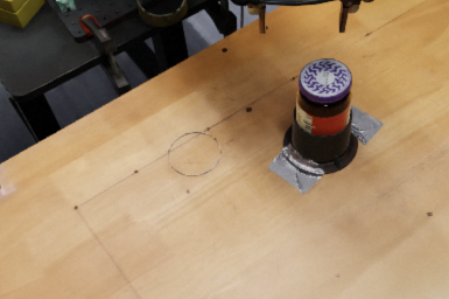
the jar lid aperture needed (cm):
6.6
farther item, the dark holder vs the tape roll:
tape roll
